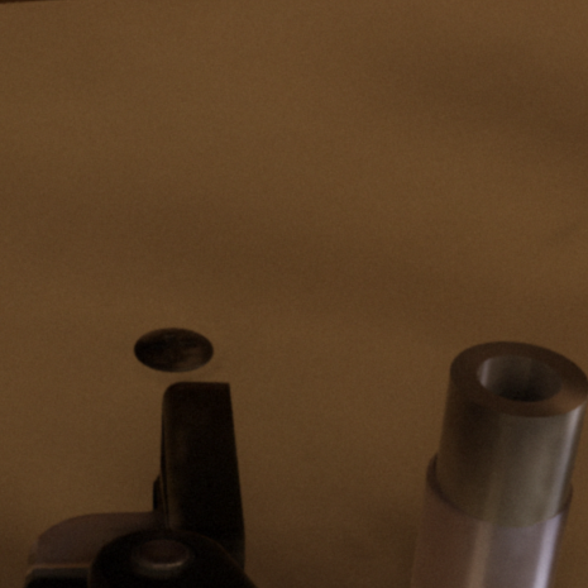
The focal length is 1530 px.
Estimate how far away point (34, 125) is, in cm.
32.7
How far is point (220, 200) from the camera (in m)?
0.300
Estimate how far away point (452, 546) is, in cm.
16.4
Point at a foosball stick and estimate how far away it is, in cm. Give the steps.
Pixel: (519, 438)
Edges: (419, 518), (562, 541)
Apparent size = √((562 − 419)² + (541 − 518)²) = 145 px
True size ≈ 1.5 cm
Distance from the camera = focal length × true size / apparent size = 1530 × 1.5 / 145 = 15.8 cm
